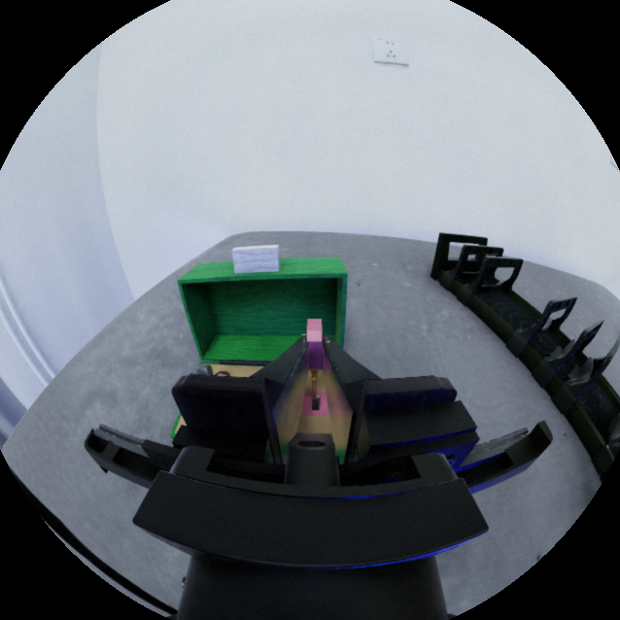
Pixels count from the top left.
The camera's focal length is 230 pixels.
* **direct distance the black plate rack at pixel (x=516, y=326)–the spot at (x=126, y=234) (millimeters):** 1183
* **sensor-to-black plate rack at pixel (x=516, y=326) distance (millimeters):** 222
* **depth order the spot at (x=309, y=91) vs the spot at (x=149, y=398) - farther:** spot at (x=309, y=91)
